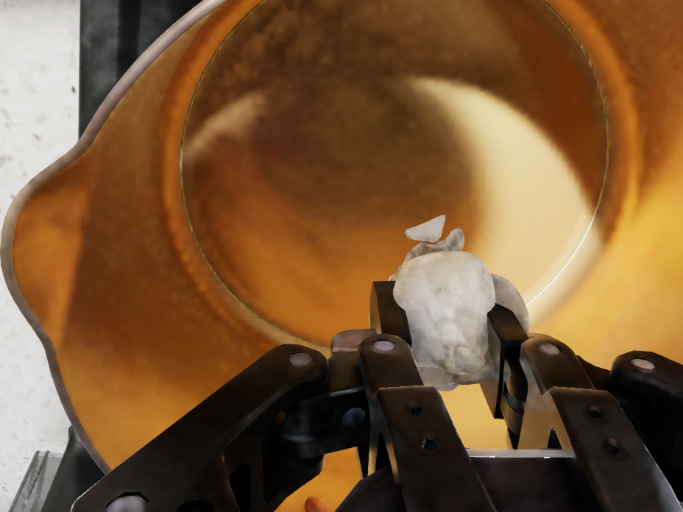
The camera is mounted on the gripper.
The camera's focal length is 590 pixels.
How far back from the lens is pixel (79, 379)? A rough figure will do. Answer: About 7 inches.
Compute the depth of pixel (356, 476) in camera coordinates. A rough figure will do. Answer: About 10 inches.
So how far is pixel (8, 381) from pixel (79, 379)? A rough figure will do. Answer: About 10 inches.
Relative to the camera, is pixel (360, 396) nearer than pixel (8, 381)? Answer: Yes.
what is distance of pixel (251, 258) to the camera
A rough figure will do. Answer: About 11 inches.
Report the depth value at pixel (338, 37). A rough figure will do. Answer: About 10 inches.
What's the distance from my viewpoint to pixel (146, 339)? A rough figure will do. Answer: About 9 inches.
